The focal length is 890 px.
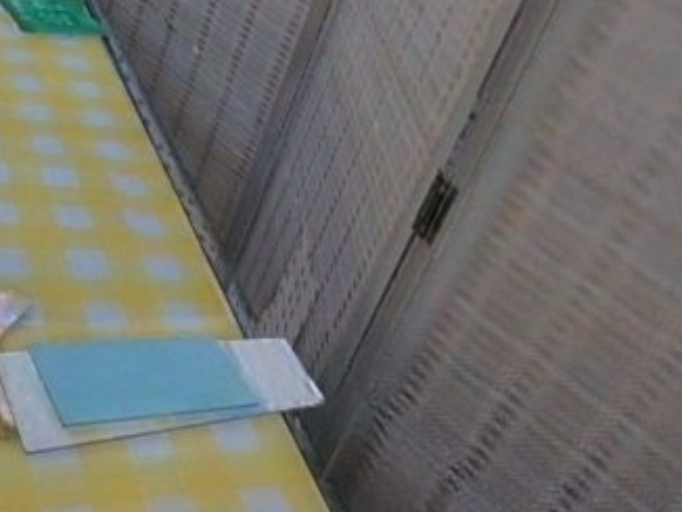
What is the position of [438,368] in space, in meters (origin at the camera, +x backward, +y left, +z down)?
(-0.656, -0.069, 0.081)

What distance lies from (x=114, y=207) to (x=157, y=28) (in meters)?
0.61

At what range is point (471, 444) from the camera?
65.9 cm

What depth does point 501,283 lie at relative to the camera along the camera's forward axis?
610 mm

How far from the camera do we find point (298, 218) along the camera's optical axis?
3.114 ft

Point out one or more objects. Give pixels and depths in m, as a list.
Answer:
- green flat packet (63, 7): 0.954 m

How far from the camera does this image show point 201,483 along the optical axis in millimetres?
505

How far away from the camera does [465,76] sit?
1.991 feet

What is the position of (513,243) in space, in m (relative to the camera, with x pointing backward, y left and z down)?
(-0.597, -0.112, -0.009)

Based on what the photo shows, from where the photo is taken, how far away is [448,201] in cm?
61.0

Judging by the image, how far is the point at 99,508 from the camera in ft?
1.53

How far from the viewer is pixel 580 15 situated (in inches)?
20.99

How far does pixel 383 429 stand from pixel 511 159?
0.24 meters
